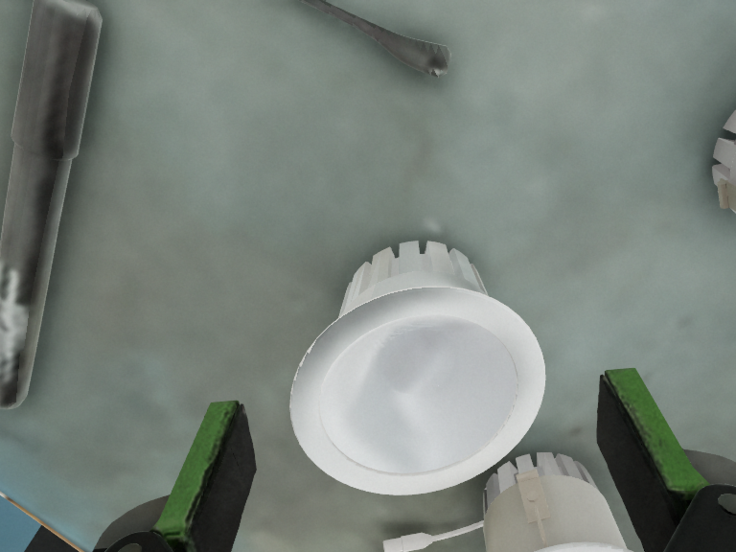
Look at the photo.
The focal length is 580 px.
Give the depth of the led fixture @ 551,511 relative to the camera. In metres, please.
about 0.202m

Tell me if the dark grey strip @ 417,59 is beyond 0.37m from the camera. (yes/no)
no

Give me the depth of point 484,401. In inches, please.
about 6.4in

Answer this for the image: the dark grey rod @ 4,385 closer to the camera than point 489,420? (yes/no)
no

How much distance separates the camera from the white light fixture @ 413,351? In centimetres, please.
about 16.4cm

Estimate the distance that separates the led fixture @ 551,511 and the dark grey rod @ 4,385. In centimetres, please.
about 19.8cm

